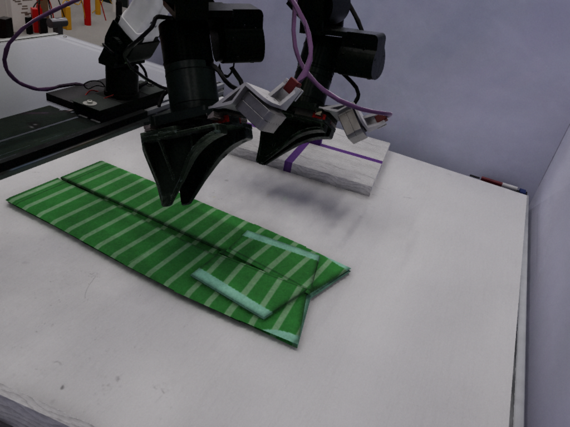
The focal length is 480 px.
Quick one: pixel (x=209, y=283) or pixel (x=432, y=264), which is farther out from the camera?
Pixel (x=432, y=264)

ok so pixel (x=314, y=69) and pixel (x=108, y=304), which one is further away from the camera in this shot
Pixel (x=314, y=69)

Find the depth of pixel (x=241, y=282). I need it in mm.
Roughly 558 mm

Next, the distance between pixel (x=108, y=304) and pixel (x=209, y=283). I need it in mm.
Roughly 109 mm

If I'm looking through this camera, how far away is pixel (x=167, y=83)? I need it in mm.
Roughly 546 mm

